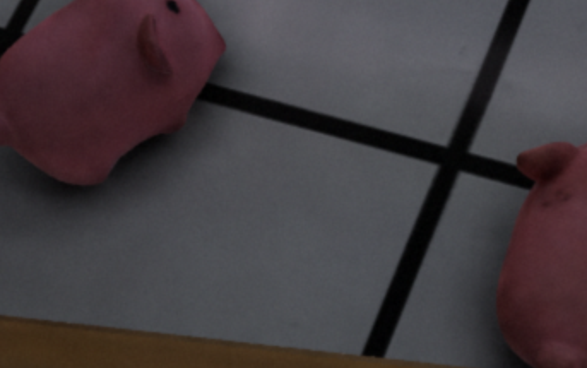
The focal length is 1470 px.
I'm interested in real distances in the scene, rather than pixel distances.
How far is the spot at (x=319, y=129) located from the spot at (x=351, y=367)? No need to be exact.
20 cm
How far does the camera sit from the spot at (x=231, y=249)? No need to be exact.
28 cm
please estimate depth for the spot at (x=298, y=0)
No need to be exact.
30 cm
